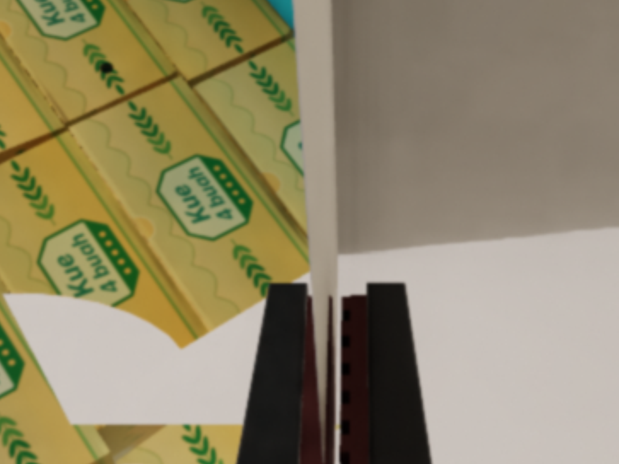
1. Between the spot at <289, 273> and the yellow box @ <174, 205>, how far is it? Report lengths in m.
0.067
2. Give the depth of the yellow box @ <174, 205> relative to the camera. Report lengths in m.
0.493
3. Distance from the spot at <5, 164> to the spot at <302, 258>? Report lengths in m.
0.154
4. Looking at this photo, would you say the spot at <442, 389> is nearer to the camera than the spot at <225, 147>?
Yep.
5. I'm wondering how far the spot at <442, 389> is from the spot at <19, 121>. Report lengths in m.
0.355
